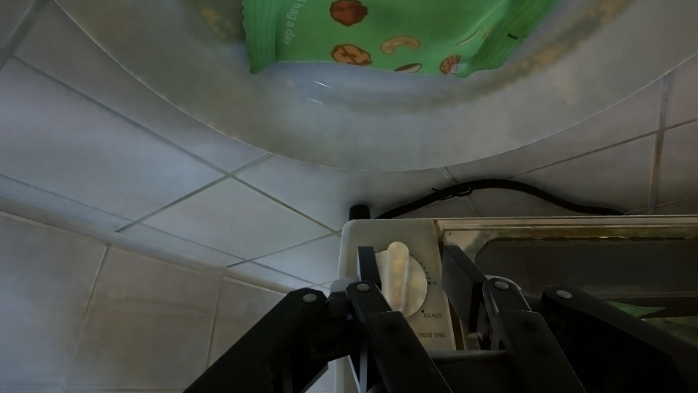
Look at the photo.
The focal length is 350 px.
The camera sees the black power cord seen at 462,186 at a depth of 9.1 inches.
The camera sees the surface at 532,1 at a depth of 4.4 inches.
The camera sees the surface at 697,354 at a depth of 3.5 inches.
The camera sees the surface at 229,68 at a depth of 5.1 inches.
